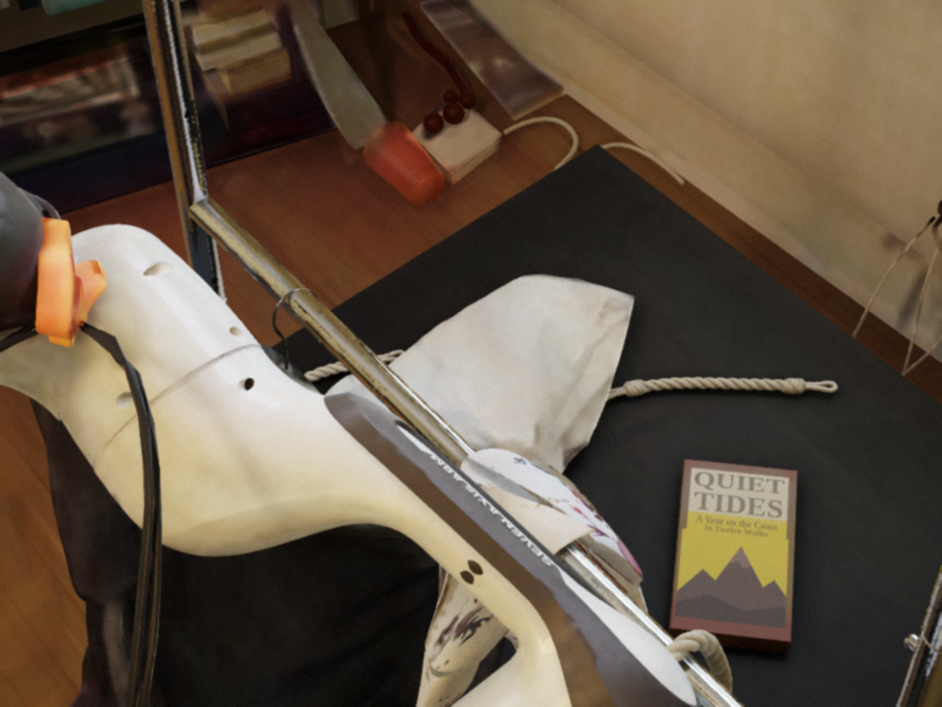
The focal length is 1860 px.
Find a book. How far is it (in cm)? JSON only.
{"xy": [757, 505], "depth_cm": 170.3}
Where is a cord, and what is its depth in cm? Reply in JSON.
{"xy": [684, 382], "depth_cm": 180.7}
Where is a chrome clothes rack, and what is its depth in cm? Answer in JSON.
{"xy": [179, 130], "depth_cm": 135.3}
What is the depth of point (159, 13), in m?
1.27
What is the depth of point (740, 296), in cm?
189.5
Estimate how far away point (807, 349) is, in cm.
184.9
